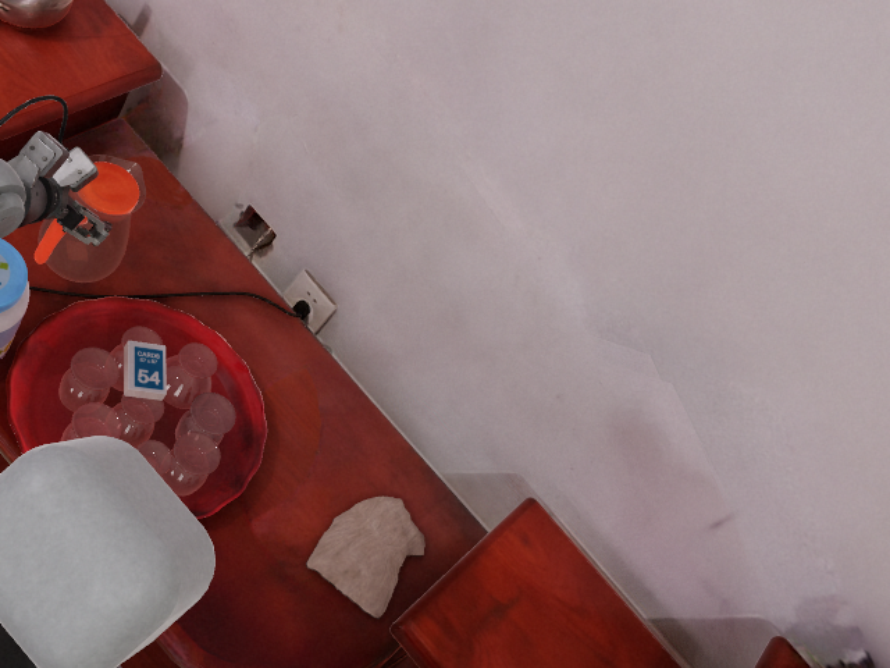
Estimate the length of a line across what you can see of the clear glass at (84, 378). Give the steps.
Real span ≈ 6.4 cm
Opposite edges: (67, 370), (109, 391)
Span in the image = √((109 − 67)² + (391 − 370)²) = 47 px
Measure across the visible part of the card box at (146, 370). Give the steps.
Real span ≈ 5.6 cm
Opposite edges: (124, 370), (165, 370)
Span in the image = 165 − 124 = 41 px
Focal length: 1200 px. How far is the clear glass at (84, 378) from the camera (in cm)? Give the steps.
Distance from the camera = focal length × real span ÷ span in the image = 1200 × 6.4 ÷ 47 = 163.4 cm
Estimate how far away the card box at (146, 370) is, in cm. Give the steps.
Distance from the camera = focal length × real span ÷ span in the image = 1200 × 5.6 ÷ 41 = 163.9 cm
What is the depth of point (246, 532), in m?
1.723
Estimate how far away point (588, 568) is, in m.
1.811
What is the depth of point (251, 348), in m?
1.890
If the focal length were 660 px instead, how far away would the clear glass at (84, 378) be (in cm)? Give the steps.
Distance from the camera = focal length × real span ÷ span in the image = 660 × 6.4 ÷ 47 = 89.9 cm
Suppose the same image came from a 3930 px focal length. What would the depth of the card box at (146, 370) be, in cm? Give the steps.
Distance from the camera = focal length × real span ÷ span in the image = 3930 × 5.6 ÷ 41 = 536.8 cm
